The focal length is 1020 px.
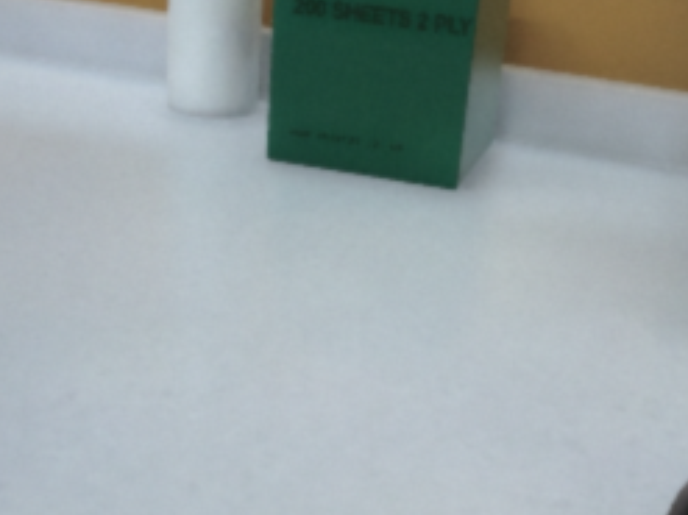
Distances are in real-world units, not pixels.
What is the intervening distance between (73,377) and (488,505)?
0.15 metres

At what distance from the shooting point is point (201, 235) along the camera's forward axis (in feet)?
1.61

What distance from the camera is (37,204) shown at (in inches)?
20.28

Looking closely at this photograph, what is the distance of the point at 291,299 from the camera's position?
16.89 inches

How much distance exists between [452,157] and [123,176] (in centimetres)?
17.9

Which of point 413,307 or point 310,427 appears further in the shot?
point 413,307

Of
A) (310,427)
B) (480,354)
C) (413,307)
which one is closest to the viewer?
(310,427)

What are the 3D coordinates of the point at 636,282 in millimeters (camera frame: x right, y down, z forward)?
(138, 12, 468)

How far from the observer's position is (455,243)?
0.50 metres

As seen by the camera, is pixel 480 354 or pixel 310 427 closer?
pixel 310 427

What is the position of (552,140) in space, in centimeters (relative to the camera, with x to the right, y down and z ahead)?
(14.2, -7.9, 67.9)

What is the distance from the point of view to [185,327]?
0.40 meters

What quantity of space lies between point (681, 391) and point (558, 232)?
0.17 metres

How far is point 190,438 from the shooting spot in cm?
32.7

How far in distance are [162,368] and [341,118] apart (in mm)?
255

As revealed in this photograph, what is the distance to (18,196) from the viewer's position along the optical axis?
524 mm

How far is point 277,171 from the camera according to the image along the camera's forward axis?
0.59m
